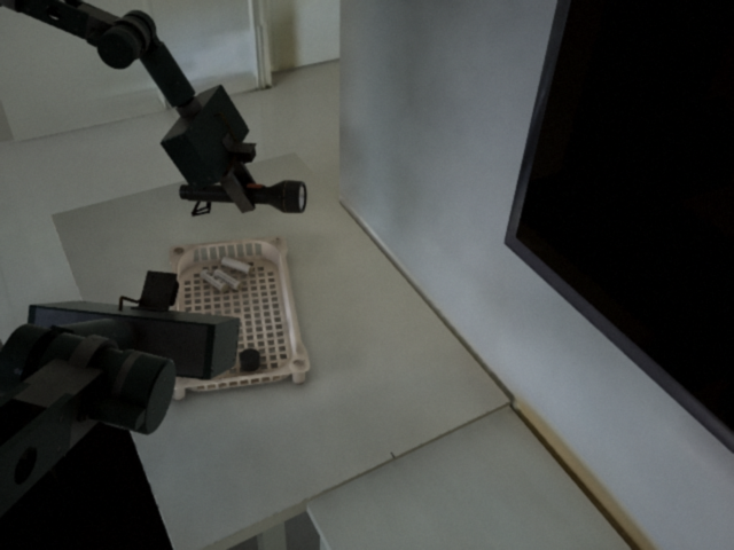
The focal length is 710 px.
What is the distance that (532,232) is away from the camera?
63.3 centimetres

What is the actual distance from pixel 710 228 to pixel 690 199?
0.02m

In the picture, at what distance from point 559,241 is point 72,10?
66.8cm

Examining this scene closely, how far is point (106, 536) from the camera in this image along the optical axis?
919 millimetres

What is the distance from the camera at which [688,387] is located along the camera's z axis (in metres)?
0.53

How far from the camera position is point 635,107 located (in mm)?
490

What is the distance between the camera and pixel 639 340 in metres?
0.56

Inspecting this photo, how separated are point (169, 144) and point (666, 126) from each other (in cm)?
68.1

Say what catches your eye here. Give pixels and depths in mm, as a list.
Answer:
- black flashlight (278, 197): 1053 mm
- white tray (179, 256): 1069 mm

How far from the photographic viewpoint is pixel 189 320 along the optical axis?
22.17 inches

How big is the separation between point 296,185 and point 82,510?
537 mm

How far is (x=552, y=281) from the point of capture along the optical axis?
2.068ft

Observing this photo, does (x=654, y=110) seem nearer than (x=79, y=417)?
No

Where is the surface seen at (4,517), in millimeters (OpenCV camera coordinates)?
(-457, 305, 889)

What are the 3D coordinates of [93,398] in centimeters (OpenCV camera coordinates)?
(-15.3, 6.9, 39.6)

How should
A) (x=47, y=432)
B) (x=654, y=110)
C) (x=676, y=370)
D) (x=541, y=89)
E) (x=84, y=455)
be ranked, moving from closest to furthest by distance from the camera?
(x=47, y=432) → (x=654, y=110) → (x=676, y=370) → (x=541, y=89) → (x=84, y=455)

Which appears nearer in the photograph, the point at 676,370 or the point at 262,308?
the point at 676,370

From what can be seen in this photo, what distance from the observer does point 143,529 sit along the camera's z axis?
0.93 metres
